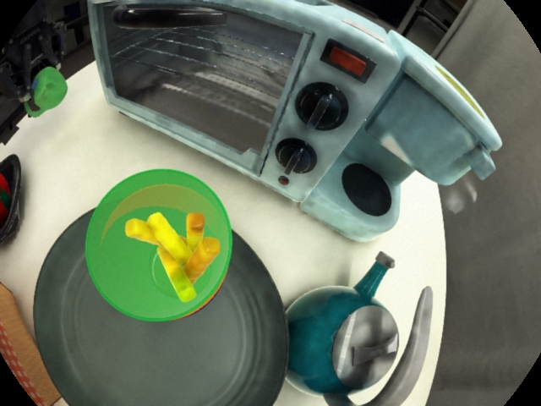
Need to know if the teal kettle seen at (324, 306) is further from the camera than the light blue toaster oven seen at (321, 93).
a: Yes
b: No

a

Need to know if the point at (436, 296) is further from the camera than the kettle lid seen at (353, 365).
a: No
b: Yes

b

Need to know if the point at (73, 296) is further from the camera than the toy chip seen at (140, 229).
a: No
b: Yes

b

Need to know if the point at (369, 217) is further from the camera than the point at (430, 310).
a: Yes
b: No

a

Need to know if the point at (389, 315) is further from the camera than the point at (376, 194).
a: Yes
b: No

b

